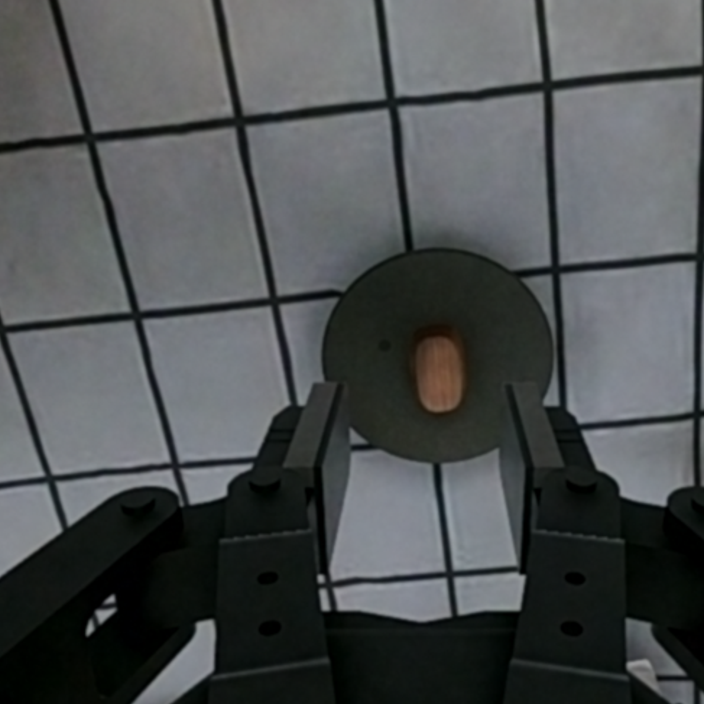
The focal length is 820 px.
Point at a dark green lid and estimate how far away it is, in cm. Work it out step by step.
Pixel: (428, 399)
Edge pixels: (357, 434), (514, 273)
Apparent size = √((514 - 357)² + (434 - 273)²) = 225 px
True size ≈ 6.0 cm
Depth = focal length × true size / apparent size = 820 × 6.0 / 225 = 21.9 cm
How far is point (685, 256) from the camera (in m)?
0.215
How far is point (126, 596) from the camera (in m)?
0.124
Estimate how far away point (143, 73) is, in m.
0.199
